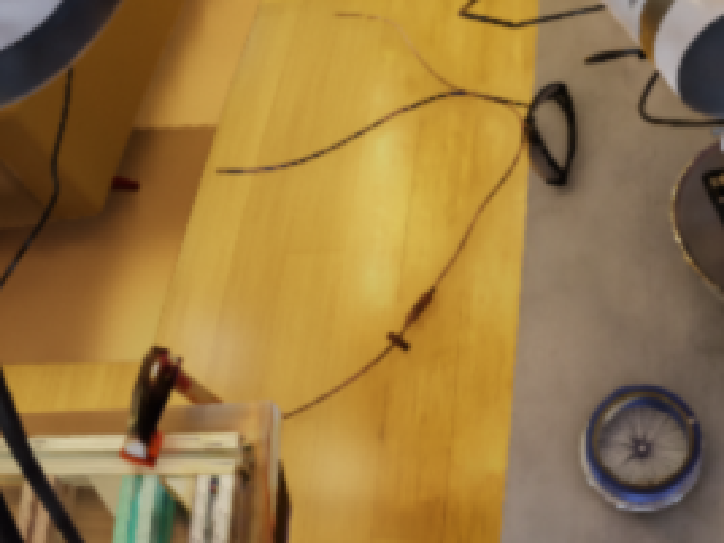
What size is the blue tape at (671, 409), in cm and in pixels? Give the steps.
Actual span ≈ 9.4 cm
Edges: (586, 443), (702, 443)
Apparent span = 702 - 586 = 116 px
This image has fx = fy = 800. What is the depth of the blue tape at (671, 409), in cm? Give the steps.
Distance from the camera = focal length × actual span / apparent span = 800 × 9.4 / 116 = 64.8 cm
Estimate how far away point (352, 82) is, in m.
1.964
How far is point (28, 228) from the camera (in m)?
1.959
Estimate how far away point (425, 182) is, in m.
1.775
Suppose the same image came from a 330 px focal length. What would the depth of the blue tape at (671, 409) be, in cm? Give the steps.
Distance from the camera = focal length × actual span / apparent span = 330 × 9.4 / 116 = 26.7 cm
